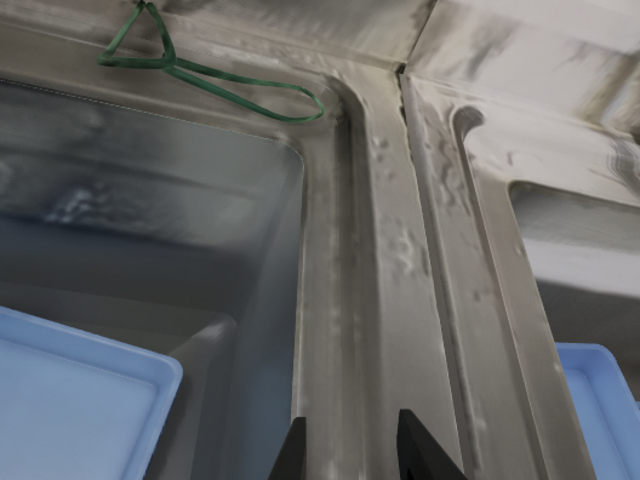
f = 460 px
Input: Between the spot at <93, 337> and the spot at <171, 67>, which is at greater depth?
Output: spot at <93, 337>
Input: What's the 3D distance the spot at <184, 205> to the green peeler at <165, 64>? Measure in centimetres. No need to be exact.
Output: 11
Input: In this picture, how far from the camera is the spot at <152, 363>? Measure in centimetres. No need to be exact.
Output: 42
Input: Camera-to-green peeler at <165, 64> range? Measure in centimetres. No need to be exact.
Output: 29
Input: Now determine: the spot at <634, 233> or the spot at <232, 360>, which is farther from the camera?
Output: spot at <232, 360>
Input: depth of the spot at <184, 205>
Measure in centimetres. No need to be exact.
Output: 35
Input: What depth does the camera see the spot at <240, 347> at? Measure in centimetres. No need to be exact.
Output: 43
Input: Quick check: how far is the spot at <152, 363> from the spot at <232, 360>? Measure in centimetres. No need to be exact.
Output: 8
